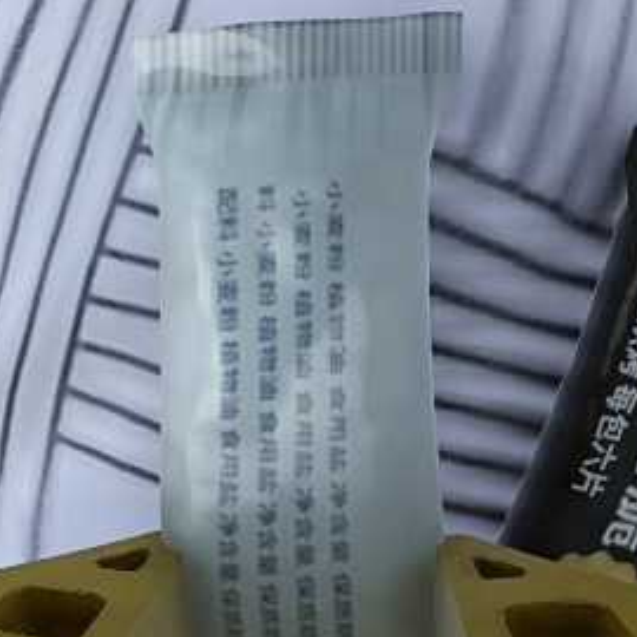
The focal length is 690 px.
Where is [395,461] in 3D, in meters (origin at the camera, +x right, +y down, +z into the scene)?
(0.008, 0.016, 0.076)

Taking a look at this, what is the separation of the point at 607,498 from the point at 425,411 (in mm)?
58

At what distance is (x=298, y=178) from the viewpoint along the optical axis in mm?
73

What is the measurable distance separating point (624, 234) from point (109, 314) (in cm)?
9.4

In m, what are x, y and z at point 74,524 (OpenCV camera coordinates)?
(-0.050, 0.043, 0.130)

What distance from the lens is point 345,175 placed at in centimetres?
7.3

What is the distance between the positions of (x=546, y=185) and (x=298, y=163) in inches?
2.42

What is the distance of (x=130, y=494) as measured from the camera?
0.421ft

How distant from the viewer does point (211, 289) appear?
7.3cm

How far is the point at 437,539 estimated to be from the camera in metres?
0.079

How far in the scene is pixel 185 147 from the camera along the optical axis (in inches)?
2.88

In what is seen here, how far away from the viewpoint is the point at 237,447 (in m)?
0.077

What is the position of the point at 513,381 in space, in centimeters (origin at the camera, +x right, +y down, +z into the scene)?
(3.7, 1.2, 12.6)

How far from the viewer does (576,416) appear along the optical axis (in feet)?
0.370

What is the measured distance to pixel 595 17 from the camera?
11.0cm
